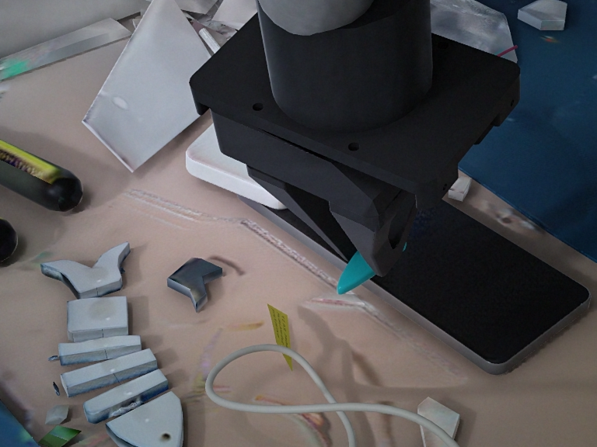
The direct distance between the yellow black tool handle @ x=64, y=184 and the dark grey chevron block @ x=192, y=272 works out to 8.2 cm.
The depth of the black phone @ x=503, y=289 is 55.3 cm.
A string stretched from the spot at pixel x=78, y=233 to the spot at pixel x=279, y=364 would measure 13.2 cm.
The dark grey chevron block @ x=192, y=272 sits 56.6 cm from the camera.
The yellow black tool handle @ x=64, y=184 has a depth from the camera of 59.5 cm.
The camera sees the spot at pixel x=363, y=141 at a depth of 40.8 cm.
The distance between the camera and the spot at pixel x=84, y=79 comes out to 70.2 cm.
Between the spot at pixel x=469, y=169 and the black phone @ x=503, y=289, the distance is 9.9 cm.
